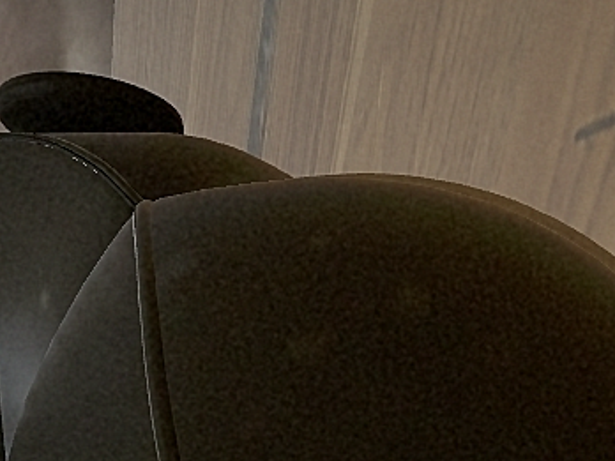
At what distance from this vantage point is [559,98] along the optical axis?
0.797ft

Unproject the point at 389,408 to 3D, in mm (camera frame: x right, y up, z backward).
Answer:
(3, -6, -47)

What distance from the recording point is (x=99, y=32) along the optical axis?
73.7cm

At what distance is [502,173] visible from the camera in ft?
0.88

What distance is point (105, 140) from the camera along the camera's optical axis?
9.3 centimetres

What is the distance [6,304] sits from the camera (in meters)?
0.09

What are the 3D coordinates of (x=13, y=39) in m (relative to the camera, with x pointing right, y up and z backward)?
(-0.150, 0.097, -0.717)

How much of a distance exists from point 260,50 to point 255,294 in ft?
1.30

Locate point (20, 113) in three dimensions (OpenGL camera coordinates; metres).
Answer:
(-0.025, 0.010, -0.120)

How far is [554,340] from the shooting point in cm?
5.0

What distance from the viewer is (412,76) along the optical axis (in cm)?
31.2

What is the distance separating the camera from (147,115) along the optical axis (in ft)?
0.39

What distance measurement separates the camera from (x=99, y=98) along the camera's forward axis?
0.12 meters
